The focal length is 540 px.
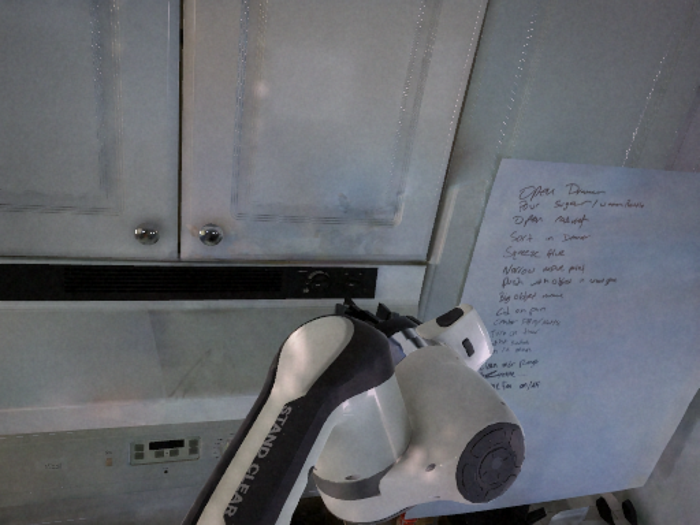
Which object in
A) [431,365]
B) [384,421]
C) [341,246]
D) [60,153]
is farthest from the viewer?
[341,246]

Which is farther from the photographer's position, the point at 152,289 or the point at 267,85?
the point at 152,289

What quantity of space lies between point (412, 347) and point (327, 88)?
13.94 inches

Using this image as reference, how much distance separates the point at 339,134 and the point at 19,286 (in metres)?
0.458

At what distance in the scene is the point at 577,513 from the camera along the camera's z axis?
1341 millimetres

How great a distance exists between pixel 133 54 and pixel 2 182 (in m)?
0.220

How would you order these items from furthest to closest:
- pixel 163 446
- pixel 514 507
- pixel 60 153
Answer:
pixel 514 507 → pixel 163 446 → pixel 60 153

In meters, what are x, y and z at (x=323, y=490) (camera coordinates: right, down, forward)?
(-0.022, 0.190, 0.449)

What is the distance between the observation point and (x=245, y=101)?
670 millimetres

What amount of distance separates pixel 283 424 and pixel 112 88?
467 mm

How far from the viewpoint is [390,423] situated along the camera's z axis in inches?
16.77

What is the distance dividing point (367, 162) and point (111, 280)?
381mm

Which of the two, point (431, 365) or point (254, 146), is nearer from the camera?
point (431, 365)

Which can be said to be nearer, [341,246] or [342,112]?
[342,112]

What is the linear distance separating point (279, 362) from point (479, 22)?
20.67 inches

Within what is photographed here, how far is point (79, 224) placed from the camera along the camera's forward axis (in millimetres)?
685

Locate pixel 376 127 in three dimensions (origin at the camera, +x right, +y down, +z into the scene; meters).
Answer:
(0.036, -0.181, 0.725)

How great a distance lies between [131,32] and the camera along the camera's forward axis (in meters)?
0.600

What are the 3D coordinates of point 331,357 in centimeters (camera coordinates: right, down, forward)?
(-1.4, 7.1, 40.3)

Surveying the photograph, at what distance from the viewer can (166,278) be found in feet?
2.433

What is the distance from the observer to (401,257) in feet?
2.741

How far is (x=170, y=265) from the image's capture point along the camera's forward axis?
73.8 cm

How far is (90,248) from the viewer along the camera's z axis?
27.65 inches
